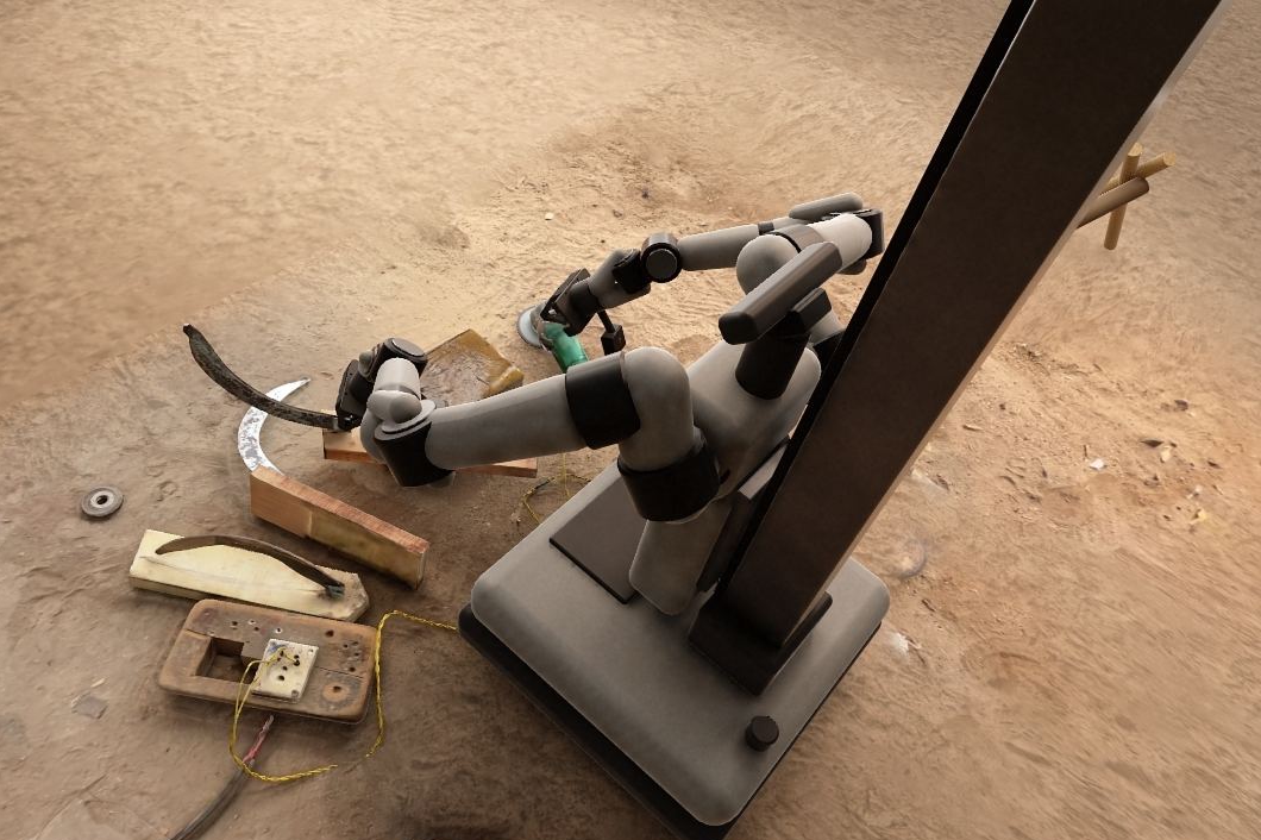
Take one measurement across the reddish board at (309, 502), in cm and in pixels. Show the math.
Actual size ≈ 39.7 cm
Endpoints: (238, 445), (417, 589)
Size in pixels = sqrt((417 - 238)^2 + (589 - 445)^2) = 230 px
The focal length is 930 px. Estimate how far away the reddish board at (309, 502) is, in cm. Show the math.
Depth = focal length * actual size / size in pixels = 930 * 39.7 / 230 = 160.5 cm
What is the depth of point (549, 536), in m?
1.36
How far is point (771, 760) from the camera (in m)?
1.23
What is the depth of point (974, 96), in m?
0.67
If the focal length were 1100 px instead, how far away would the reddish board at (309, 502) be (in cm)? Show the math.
Depth = focal length * actual size / size in pixels = 1100 * 39.7 / 230 = 189.9 cm
